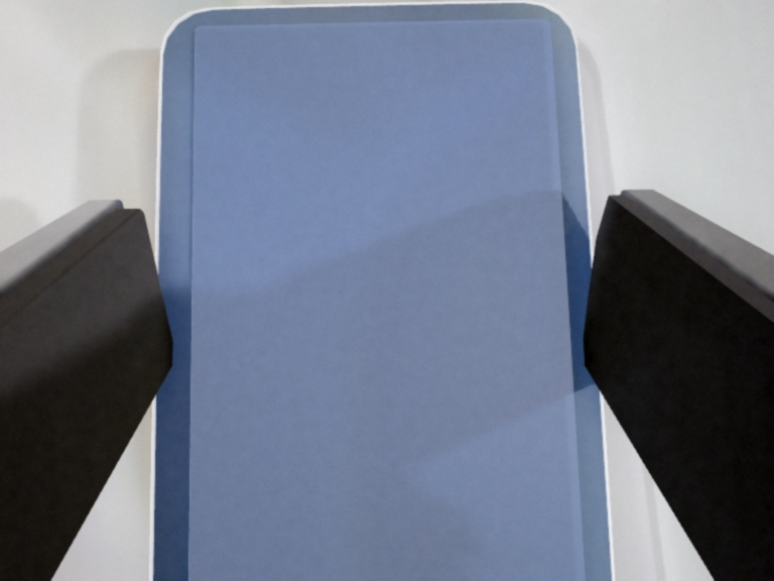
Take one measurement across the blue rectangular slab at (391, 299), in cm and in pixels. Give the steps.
Real size ≈ 5.3 cm
Opposite edges: (191, 299), (568, 299)
Apparent size = 568 - 191 = 377 px
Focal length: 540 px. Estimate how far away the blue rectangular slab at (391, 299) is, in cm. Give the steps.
Depth = focal length · real size / apparent size = 540 · 5.3 / 377 = 7.6 cm
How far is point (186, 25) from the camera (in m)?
0.08
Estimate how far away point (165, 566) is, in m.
0.07
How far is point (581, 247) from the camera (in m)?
0.08
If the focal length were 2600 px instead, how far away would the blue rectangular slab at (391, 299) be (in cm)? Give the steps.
Depth = focal length · real size / apparent size = 2600 · 5.3 / 377 = 36.6 cm
